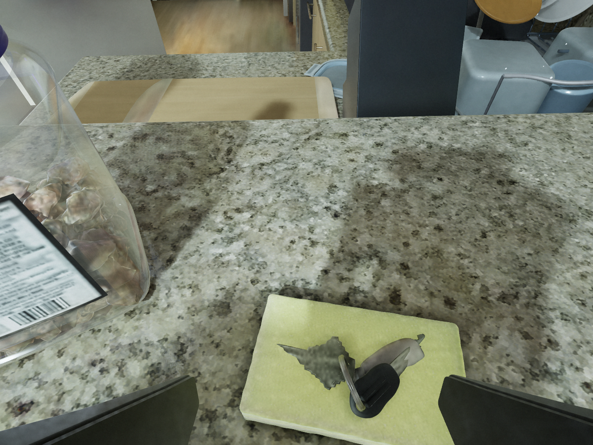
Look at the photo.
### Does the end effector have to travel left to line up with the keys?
No

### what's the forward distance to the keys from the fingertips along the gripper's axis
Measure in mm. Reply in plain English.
52 mm or so.

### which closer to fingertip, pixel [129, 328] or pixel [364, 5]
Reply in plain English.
It would be pixel [129, 328].

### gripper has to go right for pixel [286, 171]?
No

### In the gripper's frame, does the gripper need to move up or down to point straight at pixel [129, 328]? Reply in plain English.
Move down.

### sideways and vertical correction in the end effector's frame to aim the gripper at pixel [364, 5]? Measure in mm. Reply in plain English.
It's 75 mm to the right and 151 mm up.

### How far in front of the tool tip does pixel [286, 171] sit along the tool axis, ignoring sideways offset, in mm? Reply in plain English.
243 mm from the fingertips.

